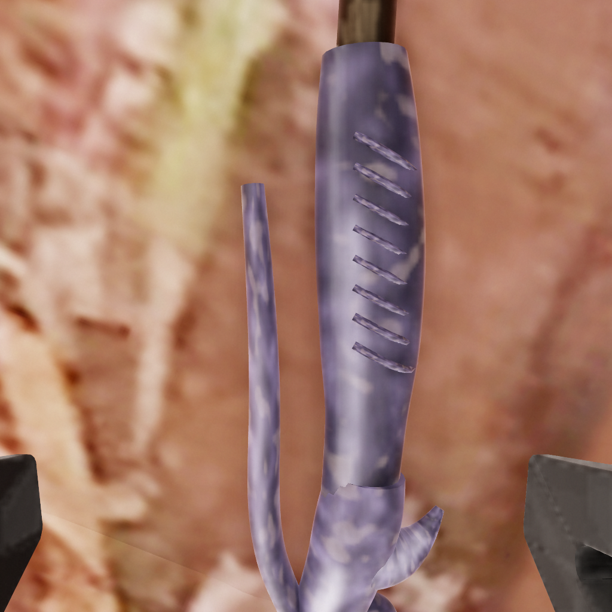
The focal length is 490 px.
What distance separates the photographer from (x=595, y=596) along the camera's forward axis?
0.203 ft

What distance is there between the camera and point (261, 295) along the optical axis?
0.123m

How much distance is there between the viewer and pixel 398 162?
4.69 inches

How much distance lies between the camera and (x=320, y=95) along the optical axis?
0.406ft

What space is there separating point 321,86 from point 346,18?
0.017 m

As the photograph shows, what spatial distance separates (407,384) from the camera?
0.426ft

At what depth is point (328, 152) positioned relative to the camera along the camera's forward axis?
0.122 m

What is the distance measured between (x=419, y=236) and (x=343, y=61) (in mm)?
46

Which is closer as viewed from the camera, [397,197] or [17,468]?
[17,468]

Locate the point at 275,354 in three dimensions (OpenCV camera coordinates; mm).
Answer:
(-8, 13, 127)

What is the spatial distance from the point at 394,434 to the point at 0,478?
0.300ft

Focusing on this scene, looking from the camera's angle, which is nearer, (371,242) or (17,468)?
(17,468)

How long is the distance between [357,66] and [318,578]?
134 mm

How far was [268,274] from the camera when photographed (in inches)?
4.88

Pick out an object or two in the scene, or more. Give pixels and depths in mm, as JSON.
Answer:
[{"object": "air blow gun", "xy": [358, 272], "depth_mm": 121}]

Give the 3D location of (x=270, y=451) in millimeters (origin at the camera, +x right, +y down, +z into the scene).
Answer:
(-9, 38, 128)

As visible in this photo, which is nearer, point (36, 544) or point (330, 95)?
point (36, 544)

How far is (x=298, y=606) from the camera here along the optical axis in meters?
0.142
